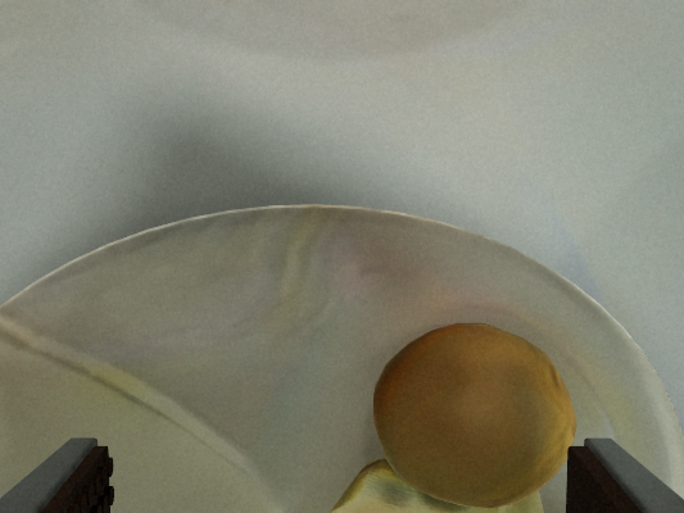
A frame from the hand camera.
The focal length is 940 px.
Camera distance of the potato at (458, 408)? I need it in centimeters. Answer: 25.2
Of the point at (127, 435) and the point at (427, 225), is the latter farther from the camera? (yes/no) Answer: no
depth from camera for the point at (155, 232)
I need it in centimeters. Answer: 24.4
Checking: how far is the point at (282, 434) from the potato at (458, 408)? I need it in centimeters. Answer: 7.5
Kindly provide the distance between the point at (155, 232) and the point at (241, 275). I need it in centimeters. Answer: 2.9
What depth would a depth sensor at the camera report for the point at (73, 378)? I need it in centimeters. Answer: 27.7
How far apart, point to point, are the point at (495, 357) and the point at (127, 435)? I need it in centimeters. Answer: 12.1
Judging from the image, how far is the point at (427, 225) from the point at (73, 378)? I need it in centimeters. Answer: 11.5
